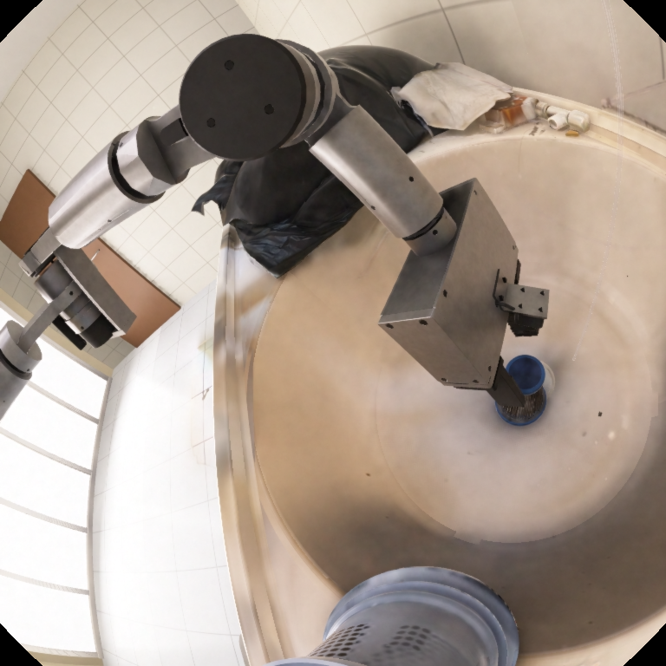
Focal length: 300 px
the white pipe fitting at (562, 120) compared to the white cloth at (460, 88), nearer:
The white pipe fitting
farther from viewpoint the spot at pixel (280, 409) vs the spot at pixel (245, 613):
The spot at pixel (280, 409)
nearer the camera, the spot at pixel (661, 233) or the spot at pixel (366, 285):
The spot at pixel (661, 233)
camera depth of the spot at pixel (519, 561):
179 mm
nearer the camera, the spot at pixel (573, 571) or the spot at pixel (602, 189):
The spot at pixel (573, 571)
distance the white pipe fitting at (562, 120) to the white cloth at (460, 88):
142 mm
